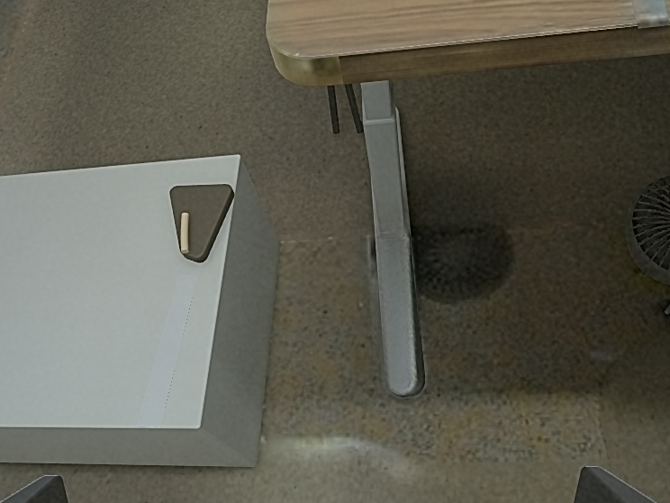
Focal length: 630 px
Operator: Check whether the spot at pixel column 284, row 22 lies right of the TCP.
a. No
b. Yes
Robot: a
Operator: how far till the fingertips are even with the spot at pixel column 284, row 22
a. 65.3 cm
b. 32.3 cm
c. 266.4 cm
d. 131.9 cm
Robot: b
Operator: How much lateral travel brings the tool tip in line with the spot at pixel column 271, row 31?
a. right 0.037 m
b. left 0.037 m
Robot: b
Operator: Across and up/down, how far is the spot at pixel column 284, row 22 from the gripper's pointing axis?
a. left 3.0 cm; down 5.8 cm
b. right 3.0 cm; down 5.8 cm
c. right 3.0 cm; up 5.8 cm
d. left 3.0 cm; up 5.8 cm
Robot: d
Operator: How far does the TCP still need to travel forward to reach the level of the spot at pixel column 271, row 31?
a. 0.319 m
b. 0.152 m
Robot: a
